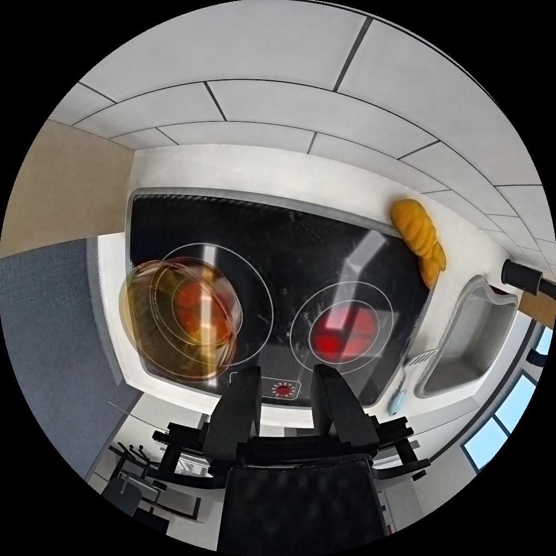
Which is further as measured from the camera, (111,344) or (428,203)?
(111,344)

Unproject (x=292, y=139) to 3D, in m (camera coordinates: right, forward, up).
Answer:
(0.009, 0.095, 0.083)

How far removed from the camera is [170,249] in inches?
5.08

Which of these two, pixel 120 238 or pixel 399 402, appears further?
pixel 399 402

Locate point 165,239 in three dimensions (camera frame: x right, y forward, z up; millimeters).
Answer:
(-85, 127, 29)

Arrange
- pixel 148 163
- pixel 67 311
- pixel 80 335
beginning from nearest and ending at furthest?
pixel 148 163 < pixel 67 311 < pixel 80 335

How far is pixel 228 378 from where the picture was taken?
161mm

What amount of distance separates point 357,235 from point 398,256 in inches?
1.56

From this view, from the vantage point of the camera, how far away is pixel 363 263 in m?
0.13

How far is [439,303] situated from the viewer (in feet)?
0.47

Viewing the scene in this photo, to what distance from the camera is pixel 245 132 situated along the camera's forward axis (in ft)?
0.30

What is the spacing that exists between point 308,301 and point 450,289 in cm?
15.2

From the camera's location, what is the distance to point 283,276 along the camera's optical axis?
134mm

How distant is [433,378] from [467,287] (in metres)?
0.16

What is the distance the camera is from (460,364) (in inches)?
8.93

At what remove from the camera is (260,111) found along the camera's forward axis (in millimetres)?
67
